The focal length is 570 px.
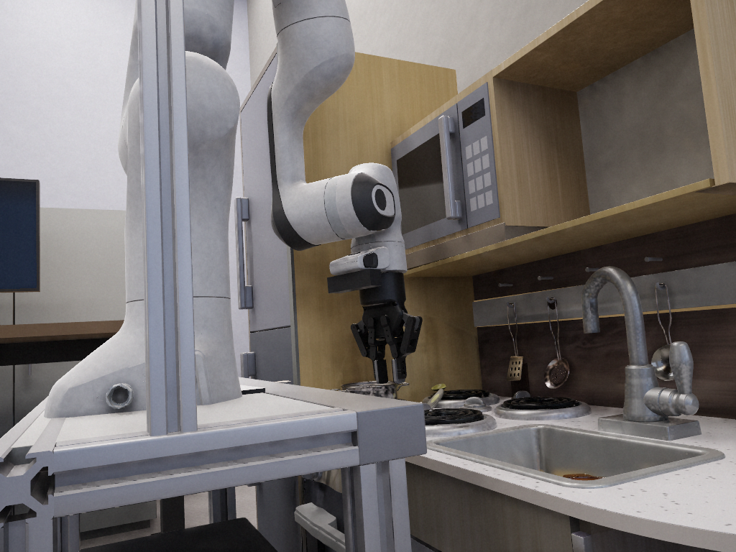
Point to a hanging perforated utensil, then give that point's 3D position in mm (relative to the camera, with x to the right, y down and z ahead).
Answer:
[561, 361], at (315, 140, 924)

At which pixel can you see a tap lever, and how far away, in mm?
[686, 366], 589 mm

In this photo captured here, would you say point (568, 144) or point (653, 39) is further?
point (568, 144)

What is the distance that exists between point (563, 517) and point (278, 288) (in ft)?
2.40

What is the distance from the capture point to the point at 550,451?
691 millimetres

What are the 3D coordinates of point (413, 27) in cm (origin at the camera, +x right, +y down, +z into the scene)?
(12.1, -65.8, 150.6)

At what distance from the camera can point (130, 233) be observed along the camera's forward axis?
59.7 cm

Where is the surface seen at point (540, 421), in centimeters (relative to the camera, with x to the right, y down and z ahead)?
(23.0, 19.4, 75.9)

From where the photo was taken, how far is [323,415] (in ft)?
1.38

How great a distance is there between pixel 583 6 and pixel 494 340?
60.6cm

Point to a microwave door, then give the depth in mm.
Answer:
(434, 160), 963 mm

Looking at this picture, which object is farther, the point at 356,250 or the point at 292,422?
the point at 356,250

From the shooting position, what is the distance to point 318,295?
1003 mm

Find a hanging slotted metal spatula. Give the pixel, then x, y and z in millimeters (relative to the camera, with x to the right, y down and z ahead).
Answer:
(516, 377), at (262, 179, 1002)

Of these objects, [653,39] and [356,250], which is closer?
[653,39]

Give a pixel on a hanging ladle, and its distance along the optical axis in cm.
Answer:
[662,358], 75.5 cm

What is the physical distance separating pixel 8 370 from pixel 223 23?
6.036 feet

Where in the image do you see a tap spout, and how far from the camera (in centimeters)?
(591,290), 71.7 centimeters

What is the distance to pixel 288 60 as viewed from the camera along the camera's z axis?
0.81m

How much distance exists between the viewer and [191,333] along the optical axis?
389 mm

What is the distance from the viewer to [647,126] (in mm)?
784

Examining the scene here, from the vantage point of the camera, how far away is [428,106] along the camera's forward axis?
1158 millimetres

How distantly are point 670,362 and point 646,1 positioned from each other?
41.1 cm
